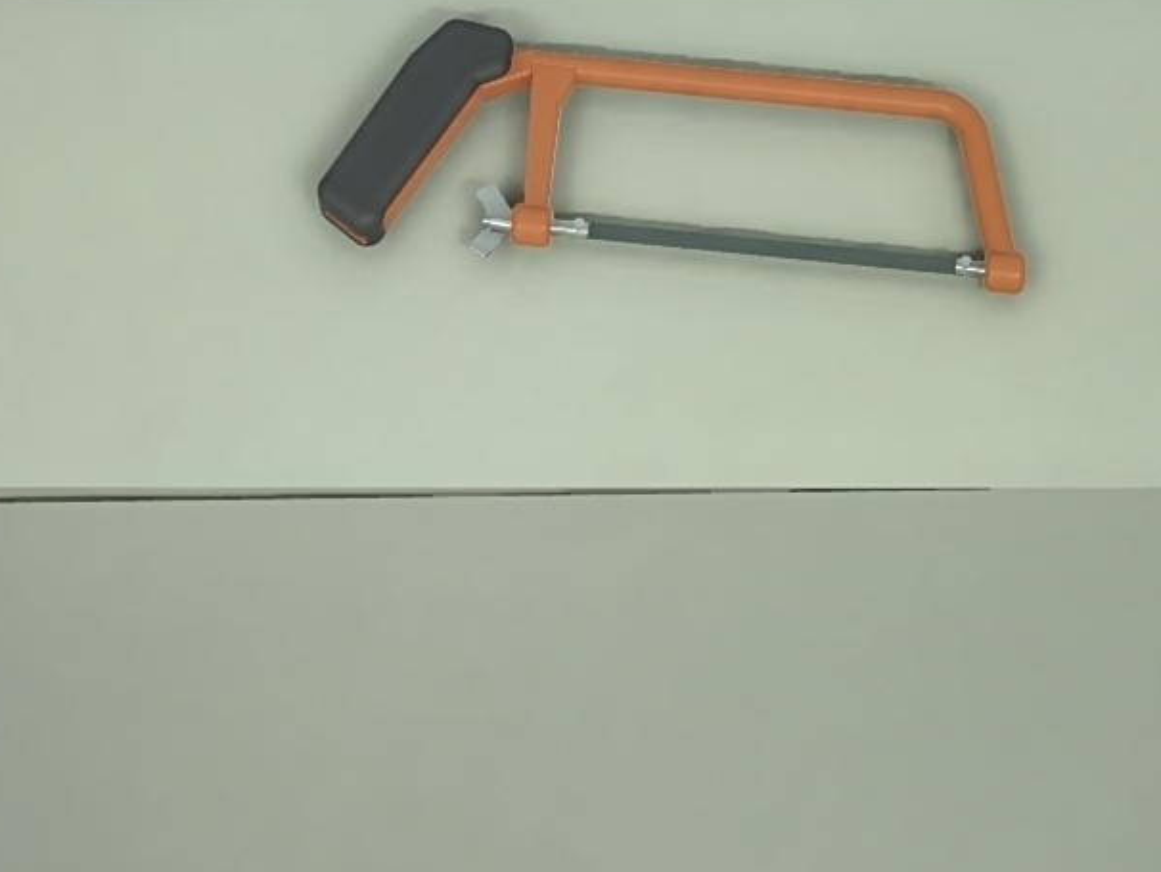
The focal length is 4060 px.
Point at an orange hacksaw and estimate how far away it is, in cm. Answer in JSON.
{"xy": [395, 163], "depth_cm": 143.9}
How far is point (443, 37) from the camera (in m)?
1.458
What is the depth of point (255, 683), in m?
1.387
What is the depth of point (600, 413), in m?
1.421
